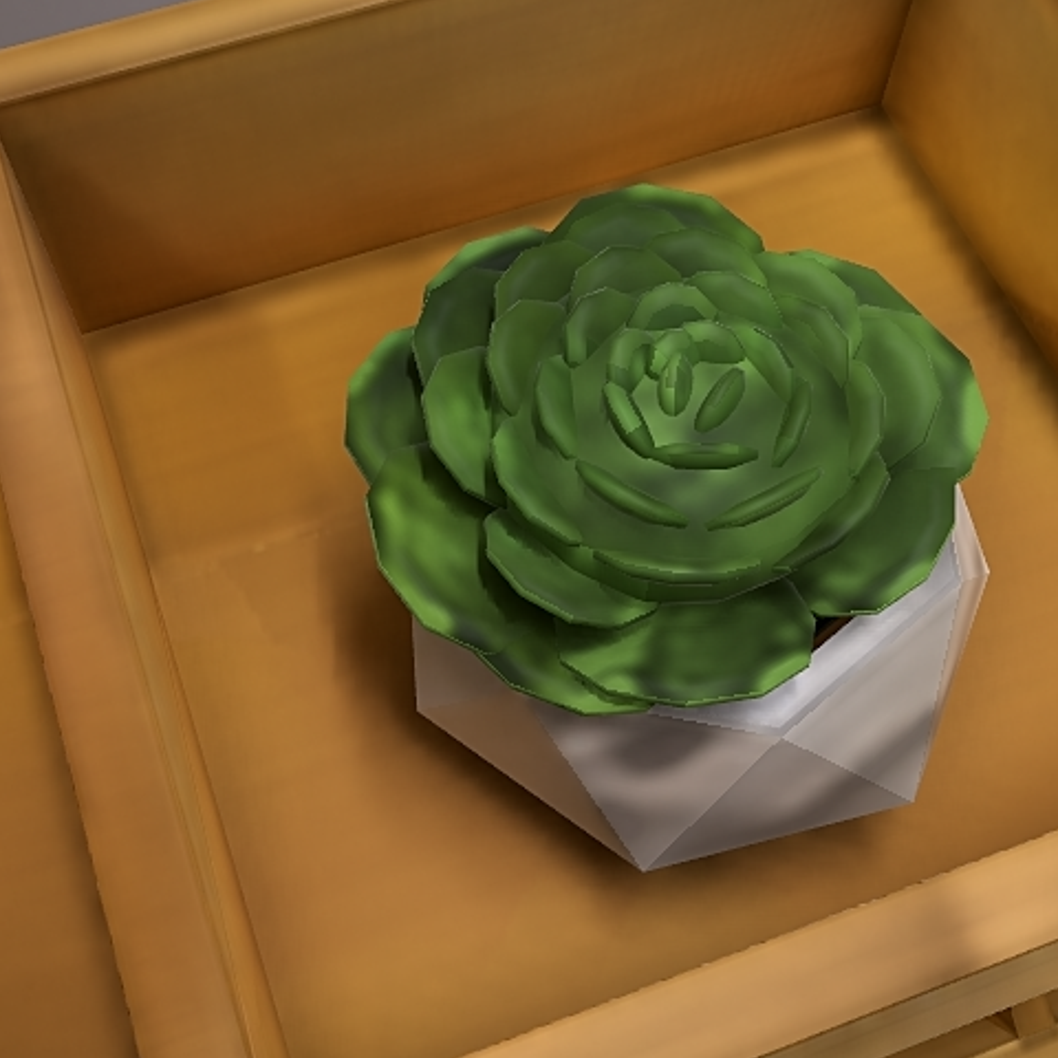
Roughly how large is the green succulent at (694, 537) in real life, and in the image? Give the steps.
Actual size: about 7.0 cm
Endpoints: (603, 194), (774, 837)
Apparent size = sqrt((774 - 603)^2 + (837 - 194)^2) = 665 px
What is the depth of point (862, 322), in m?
0.156
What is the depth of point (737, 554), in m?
0.142
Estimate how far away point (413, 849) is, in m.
0.176
